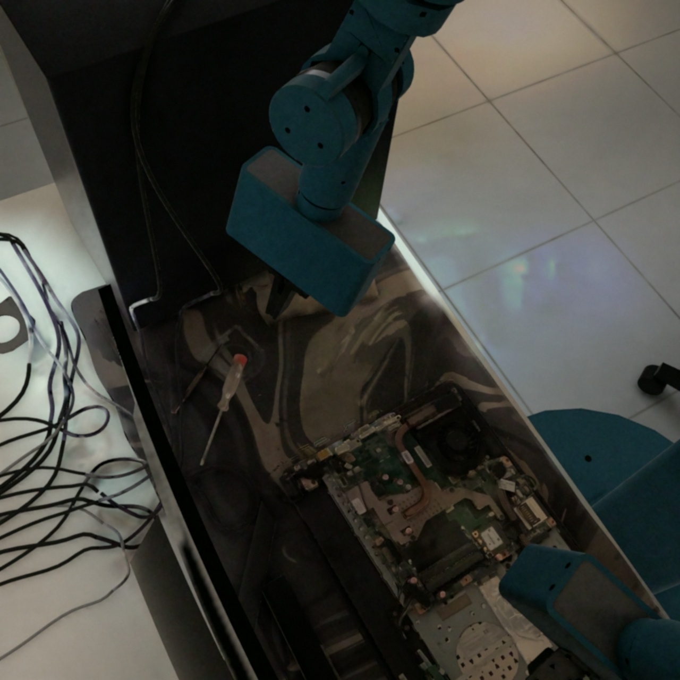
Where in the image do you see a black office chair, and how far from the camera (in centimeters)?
[652, 383], 168.6 centimeters

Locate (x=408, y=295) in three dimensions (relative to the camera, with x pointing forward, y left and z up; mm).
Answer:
(909, -85, 55)

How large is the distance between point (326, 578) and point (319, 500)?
78 millimetres

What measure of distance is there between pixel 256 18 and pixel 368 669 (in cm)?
58.6

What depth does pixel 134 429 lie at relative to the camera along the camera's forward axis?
2.620ft

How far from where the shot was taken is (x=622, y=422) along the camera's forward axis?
54.22 inches

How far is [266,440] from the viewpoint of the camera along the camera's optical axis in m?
0.80

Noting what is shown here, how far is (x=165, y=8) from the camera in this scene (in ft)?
1.81

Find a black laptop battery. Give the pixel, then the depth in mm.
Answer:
(316,666), 679 mm

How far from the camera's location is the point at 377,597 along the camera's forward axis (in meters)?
0.72

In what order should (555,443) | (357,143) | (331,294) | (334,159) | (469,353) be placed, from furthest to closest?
(555,443)
(469,353)
(331,294)
(357,143)
(334,159)

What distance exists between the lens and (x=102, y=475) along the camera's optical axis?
2.508 ft

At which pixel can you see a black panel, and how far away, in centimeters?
(166, 580), 45.8 centimeters

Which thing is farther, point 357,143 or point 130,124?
point 130,124

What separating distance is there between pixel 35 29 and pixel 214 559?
0.42 meters

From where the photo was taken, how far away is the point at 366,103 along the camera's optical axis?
18.57 inches

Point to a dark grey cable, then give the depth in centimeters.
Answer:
[181,410], 80.0 centimeters

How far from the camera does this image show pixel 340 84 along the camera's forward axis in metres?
0.44

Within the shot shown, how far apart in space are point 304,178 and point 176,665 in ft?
1.20

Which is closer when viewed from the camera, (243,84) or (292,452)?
(243,84)

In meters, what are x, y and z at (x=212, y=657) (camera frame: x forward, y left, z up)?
(0.427, 0.074, -0.184)
